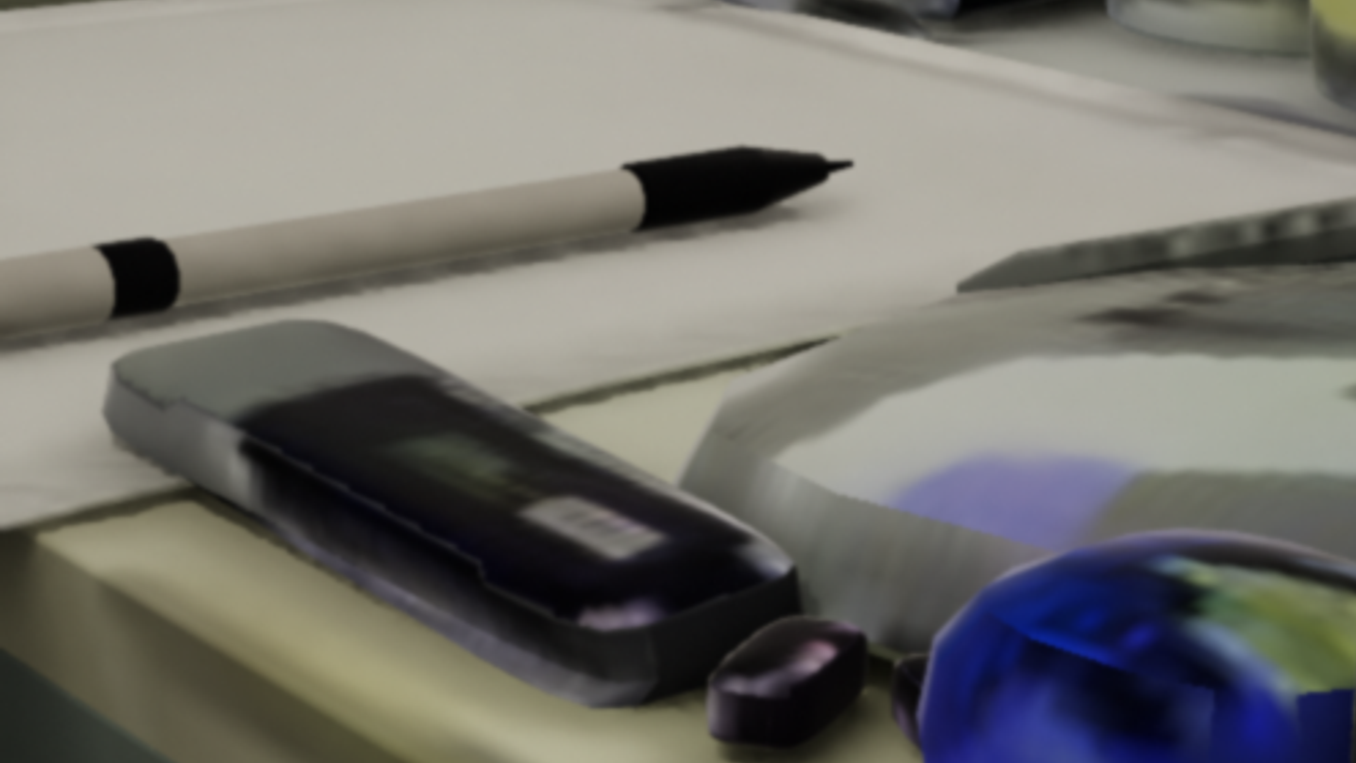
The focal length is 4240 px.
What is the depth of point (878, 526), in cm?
41.7
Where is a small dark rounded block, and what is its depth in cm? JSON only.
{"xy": [780, 701], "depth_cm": 39.4}
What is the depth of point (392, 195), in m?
0.619
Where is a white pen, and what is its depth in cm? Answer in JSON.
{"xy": [258, 255], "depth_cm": 55.0}
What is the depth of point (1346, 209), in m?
0.477
